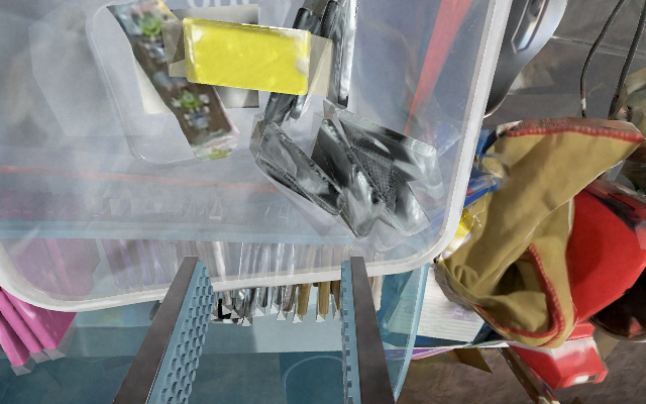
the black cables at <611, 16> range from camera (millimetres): 290
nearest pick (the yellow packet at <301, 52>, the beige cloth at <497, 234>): yellow packet
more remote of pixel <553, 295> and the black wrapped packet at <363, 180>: pixel <553, 295>
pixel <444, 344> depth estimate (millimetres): 446
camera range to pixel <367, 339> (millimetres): 104
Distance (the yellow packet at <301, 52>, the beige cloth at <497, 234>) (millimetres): 239
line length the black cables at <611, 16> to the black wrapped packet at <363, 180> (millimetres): 274
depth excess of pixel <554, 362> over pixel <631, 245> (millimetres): 76
